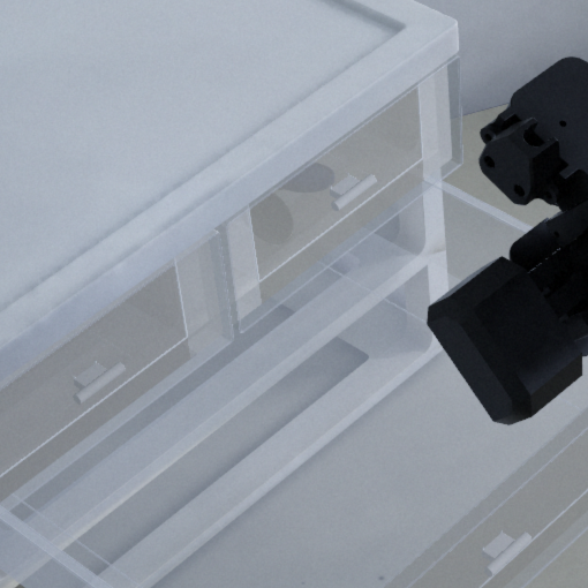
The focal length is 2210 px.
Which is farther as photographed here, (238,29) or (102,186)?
(238,29)

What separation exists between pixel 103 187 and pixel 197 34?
127 millimetres

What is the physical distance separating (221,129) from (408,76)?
10.2 centimetres

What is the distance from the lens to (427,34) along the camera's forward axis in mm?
1114

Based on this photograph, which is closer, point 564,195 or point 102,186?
point 564,195

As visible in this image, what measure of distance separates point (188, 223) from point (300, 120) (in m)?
0.09

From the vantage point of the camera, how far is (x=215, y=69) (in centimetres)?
111.3

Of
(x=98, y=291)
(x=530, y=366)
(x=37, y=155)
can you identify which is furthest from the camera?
(x=37, y=155)

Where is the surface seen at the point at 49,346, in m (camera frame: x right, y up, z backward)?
(-0.110, -0.024, -0.992)

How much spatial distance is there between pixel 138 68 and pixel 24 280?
164mm

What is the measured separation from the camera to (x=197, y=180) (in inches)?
41.06

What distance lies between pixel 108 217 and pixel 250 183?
70mm

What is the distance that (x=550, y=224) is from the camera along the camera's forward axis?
94.7 cm

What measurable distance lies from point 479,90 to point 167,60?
368mm

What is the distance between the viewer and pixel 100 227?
1028 mm

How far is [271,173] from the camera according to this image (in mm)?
1058

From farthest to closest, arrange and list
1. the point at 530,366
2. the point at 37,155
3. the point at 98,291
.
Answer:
the point at 37,155
the point at 98,291
the point at 530,366

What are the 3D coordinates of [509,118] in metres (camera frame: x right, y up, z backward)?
(0.091, 0.074, -0.931)

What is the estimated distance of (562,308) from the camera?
37.12 inches

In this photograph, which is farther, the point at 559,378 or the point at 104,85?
the point at 104,85

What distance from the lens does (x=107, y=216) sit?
1034 millimetres

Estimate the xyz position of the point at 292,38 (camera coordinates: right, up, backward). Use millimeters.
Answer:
(-1, 130, -1127)

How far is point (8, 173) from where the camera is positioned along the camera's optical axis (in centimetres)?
106.5
